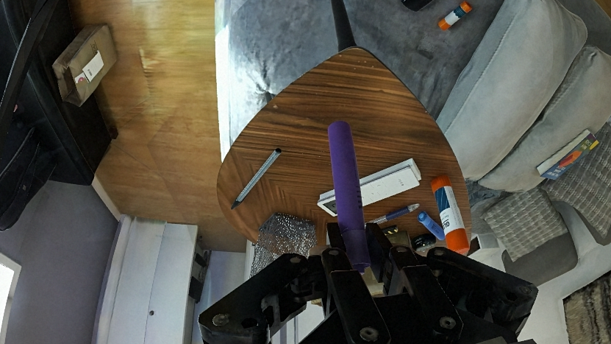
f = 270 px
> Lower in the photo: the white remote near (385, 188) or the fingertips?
the fingertips
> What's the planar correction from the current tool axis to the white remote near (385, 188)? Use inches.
right by 2.9 and down by 0.5
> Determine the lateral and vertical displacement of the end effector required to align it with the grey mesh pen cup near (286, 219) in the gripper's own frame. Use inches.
left by 2.1 and down by 3.2
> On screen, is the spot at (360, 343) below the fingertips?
yes
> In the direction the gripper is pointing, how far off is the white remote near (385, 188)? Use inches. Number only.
6.2
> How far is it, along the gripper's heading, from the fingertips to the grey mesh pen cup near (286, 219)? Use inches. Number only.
9.3
